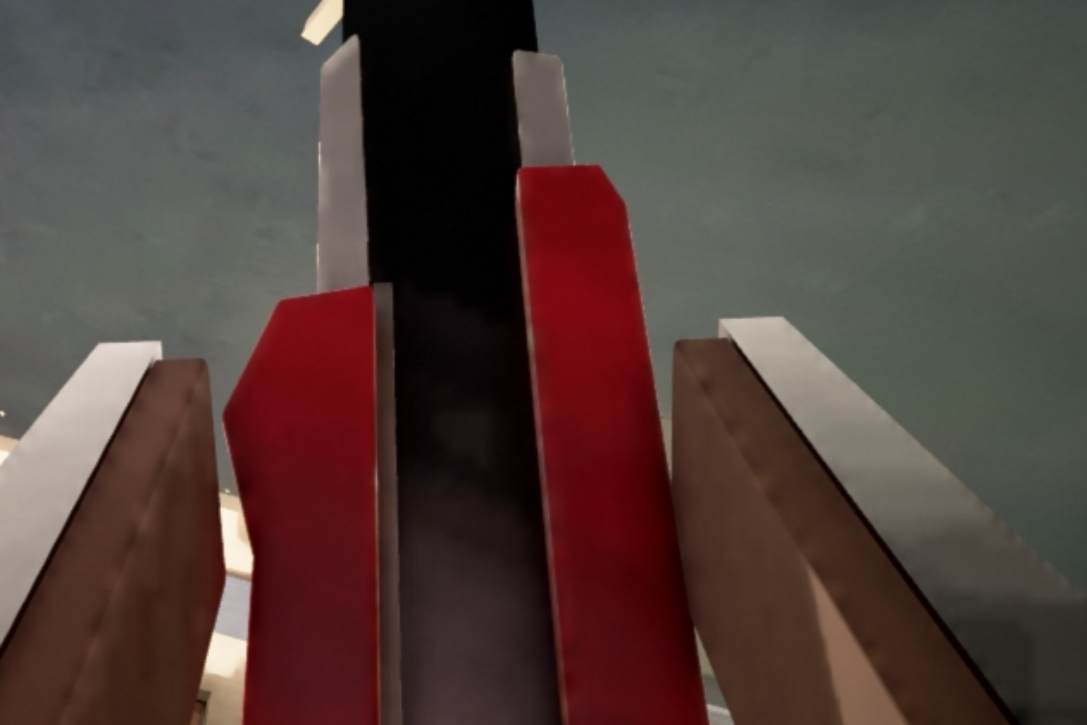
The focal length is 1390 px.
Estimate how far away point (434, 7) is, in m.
0.12
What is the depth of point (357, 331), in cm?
9.2
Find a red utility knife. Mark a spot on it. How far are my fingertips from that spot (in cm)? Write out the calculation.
Where the fingertips would meet: at (442, 461), depth ~ 8.4 cm
Red utility knife: at (522, 650), depth ~ 8.3 cm
Ahead = object depth - fingertip depth = 8.3 - 8.4 = -0.1 cm
Right of the fingertips ~ 0.5 cm
Down from the fingertips ~ 1.1 cm
Total distance = sqrt(ahead**2 + right**2 + down**2) = sqrt((-0.1)**2 + 0.5**2 + 1.1**2) = 1.2 cm
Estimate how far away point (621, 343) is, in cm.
9.1
